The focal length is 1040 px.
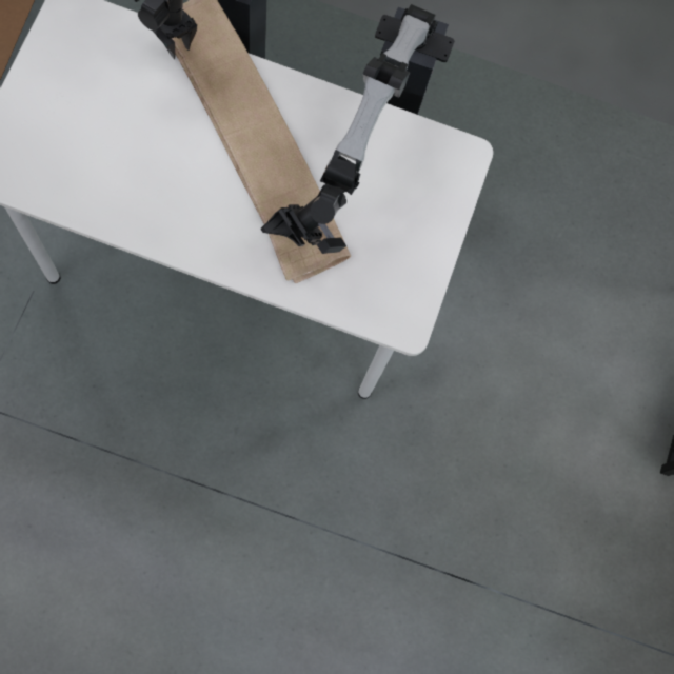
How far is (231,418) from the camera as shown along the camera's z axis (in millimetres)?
3192

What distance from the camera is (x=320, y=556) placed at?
122.32 inches

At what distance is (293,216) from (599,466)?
1420 millimetres

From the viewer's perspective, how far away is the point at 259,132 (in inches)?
101.25

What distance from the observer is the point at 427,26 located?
8.303ft

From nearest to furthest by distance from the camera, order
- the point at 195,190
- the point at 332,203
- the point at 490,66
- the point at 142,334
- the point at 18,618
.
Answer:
1. the point at 332,203
2. the point at 195,190
3. the point at 18,618
4. the point at 142,334
5. the point at 490,66

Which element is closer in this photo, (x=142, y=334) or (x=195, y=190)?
(x=195, y=190)

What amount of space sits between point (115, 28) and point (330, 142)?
61.8 centimetres

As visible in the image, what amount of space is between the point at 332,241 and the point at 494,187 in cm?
122.2

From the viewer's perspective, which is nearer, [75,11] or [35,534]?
[75,11]

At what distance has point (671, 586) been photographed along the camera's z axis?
10.385 ft

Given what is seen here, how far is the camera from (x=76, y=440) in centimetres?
313.8

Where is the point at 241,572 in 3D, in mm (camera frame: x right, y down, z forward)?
(-283, 698, 3078)

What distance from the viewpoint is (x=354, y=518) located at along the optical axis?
3.143 metres

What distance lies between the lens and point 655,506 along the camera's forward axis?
10.579 feet

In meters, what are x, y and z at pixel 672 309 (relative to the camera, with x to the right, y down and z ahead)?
(1.097, -0.091, 3.395)

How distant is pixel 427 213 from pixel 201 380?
101.6 centimetres

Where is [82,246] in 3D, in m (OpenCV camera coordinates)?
(-0.807, -0.286, 3.294)

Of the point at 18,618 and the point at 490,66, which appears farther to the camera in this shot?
the point at 490,66

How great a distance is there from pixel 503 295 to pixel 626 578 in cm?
95.6

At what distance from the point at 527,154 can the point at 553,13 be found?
21.82 inches

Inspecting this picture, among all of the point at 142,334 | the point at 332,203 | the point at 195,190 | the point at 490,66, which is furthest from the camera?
the point at 490,66

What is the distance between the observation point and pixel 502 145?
3498mm
